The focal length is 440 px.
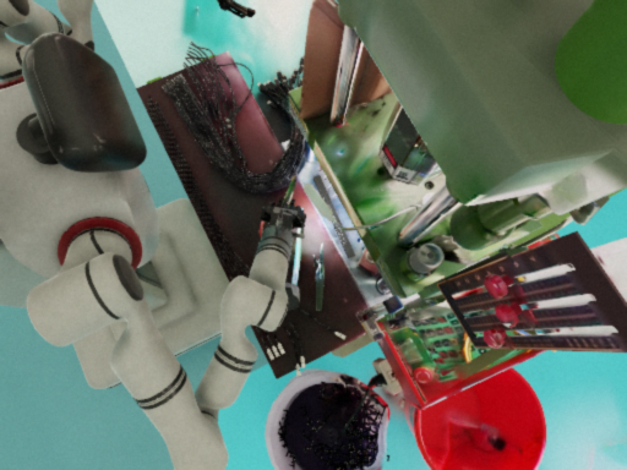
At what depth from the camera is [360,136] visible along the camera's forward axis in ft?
2.76

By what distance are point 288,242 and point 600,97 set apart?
1.638ft

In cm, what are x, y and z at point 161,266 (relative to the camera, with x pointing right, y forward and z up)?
(-50.9, 148.2, -10.4)

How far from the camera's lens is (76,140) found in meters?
0.52

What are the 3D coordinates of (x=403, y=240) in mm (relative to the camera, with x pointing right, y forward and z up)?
(155, 765, -9)

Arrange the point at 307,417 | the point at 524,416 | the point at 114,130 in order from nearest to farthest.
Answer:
the point at 114,130 → the point at 307,417 → the point at 524,416

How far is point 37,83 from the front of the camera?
20.86 inches

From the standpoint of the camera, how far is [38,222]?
1.940ft

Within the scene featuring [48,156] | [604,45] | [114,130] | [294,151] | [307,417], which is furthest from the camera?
[307,417]

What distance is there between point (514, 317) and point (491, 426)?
1404mm

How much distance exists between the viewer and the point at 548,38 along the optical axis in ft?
1.30

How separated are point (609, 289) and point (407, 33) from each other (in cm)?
29.0

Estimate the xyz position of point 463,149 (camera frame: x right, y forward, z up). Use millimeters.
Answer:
(144, 425, 82)

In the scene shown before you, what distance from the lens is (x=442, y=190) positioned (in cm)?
56.2

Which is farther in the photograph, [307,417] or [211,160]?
[307,417]

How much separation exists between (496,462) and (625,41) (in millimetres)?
1575

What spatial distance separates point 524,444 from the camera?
1.48 meters

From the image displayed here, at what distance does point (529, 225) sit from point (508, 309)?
383 millimetres

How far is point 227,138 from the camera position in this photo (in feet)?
3.54

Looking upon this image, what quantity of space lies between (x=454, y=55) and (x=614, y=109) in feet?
0.44

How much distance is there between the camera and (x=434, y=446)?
1.72m

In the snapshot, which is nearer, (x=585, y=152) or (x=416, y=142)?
(x=585, y=152)

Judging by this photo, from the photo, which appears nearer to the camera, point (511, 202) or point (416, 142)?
point (511, 202)
